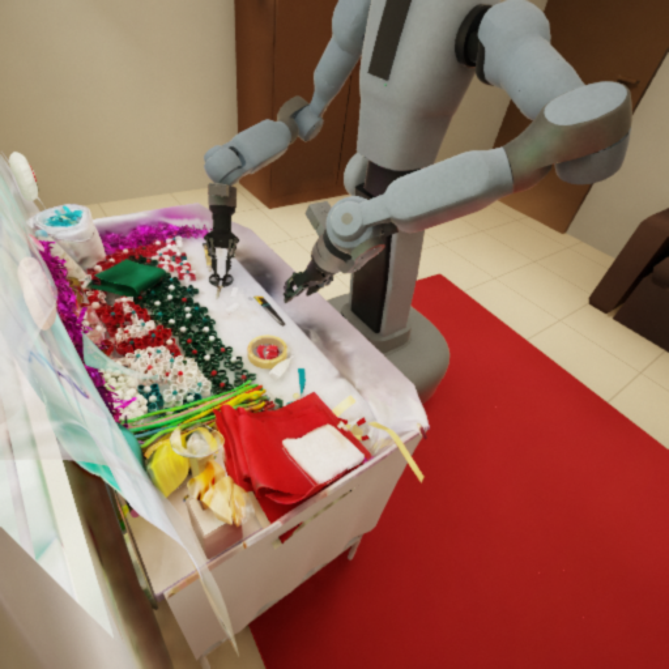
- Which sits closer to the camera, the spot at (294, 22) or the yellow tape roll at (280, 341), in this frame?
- the yellow tape roll at (280, 341)
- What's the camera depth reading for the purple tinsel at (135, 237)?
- 121 cm
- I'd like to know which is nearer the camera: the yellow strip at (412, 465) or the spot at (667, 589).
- the yellow strip at (412, 465)
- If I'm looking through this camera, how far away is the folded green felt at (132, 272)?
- 105 cm
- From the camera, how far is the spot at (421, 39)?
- 81 cm
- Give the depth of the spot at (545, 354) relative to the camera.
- 200 cm
